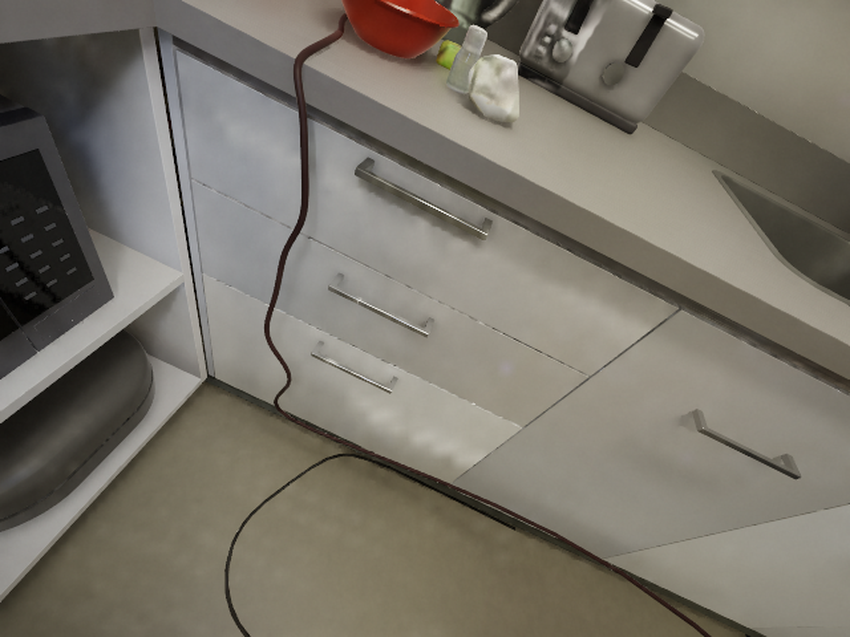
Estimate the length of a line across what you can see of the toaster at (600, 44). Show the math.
Actual size: about 25.6 cm
Edges: (538, 11), (672, 83)
Apparent size = sqrt((672 - 538)^2 + (83 - 11)^2) = 152 px
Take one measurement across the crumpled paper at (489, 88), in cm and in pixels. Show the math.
Actual size: about 5.8 cm
Edges: (469, 88), (519, 88)
Apparent size = 519 - 469 = 50 px
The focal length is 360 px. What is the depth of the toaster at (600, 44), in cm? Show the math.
Depth = focal length * actual size / apparent size = 360 * 25.6 / 152 = 60.6 cm
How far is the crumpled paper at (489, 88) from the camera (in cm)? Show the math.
Depth = focal length * actual size / apparent size = 360 * 5.8 / 50 = 41.8 cm
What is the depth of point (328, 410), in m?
0.87
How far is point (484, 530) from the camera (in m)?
1.04
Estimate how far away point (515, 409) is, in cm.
66.3
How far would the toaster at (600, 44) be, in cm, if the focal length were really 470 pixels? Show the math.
Depth = focal length * actual size / apparent size = 470 * 25.6 / 152 = 79.2 cm
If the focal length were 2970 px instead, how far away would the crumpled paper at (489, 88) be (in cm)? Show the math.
Depth = focal length * actual size / apparent size = 2970 * 5.8 / 50 = 344.5 cm
